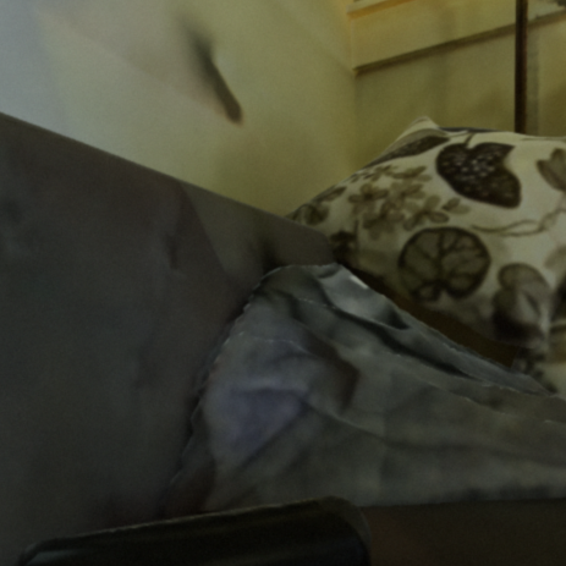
Operator: From the viewpoint of this shot, is the grey blanket at (x=389, y=430) under 700 mm away? Answer yes or no.
Robot: Yes
Operator: Determine whether the surface at (x=478, y=335) is positioned farther from the camera than the surface at (x=33, y=128). Answer yes or no.
Robot: Yes
Operator: Depth-wise, which is further back, the surface at (x=132, y=311) or the surface at (x=59, y=415)?
Robot: The surface at (x=132, y=311)
Operator: Please determine whether the surface at (x=70, y=494) is closer to the camera than the surface at (x=296, y=435). Answer yes or no.
Robot: Yes
